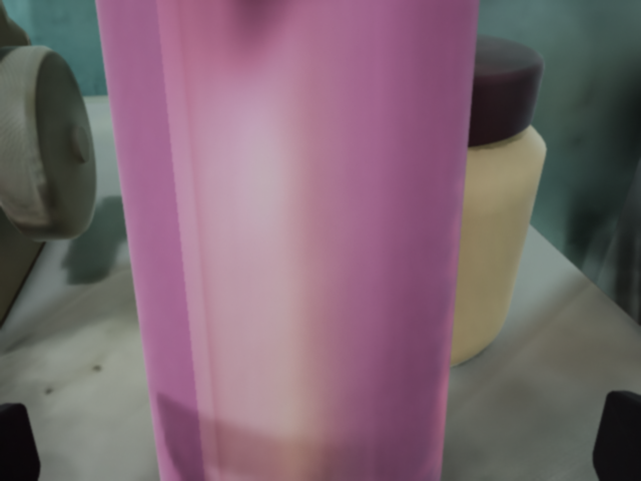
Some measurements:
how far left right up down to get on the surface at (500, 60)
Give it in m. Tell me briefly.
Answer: About 0.052 meters right and 0.053 meters up.
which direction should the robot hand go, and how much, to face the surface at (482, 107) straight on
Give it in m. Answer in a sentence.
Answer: Shift 0.044 meters right and 0.041 meters up.
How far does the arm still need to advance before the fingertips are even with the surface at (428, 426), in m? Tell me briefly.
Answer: About 0.013 meters.
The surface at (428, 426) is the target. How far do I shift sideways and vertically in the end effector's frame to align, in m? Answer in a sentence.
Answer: The gripper should go 0.022 meters right and 0.011 meters down.
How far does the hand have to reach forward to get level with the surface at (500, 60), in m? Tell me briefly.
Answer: Approx. 0.090 meters.
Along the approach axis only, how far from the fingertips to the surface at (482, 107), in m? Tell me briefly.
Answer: 0.073 meters from the fingertips.
